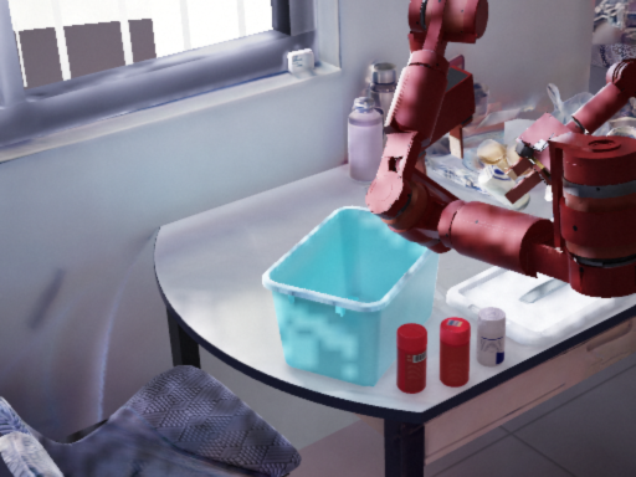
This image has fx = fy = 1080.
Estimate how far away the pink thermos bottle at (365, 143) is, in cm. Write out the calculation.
Actual span ≈ 19.3 cm
Opposite edges: (365, 96), (365, 182)
Apparent span = 182 - 96 = 86 px
Depth = focal length * actual span / apparent span = 1080 * 19.3 / 86 = 242.4 cm
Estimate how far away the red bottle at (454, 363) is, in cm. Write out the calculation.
Actual span ≈ 4.6 cm
Opposite edges: (439, 363), (469, 363)
Apparent span = 469 - 439 = 30 px
Depth = focal length * actual span / apparent span = 1080 * 4.6 / 30 = 165.6 cm
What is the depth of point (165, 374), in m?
2.30
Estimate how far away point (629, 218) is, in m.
1.16
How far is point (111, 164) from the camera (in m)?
2.15
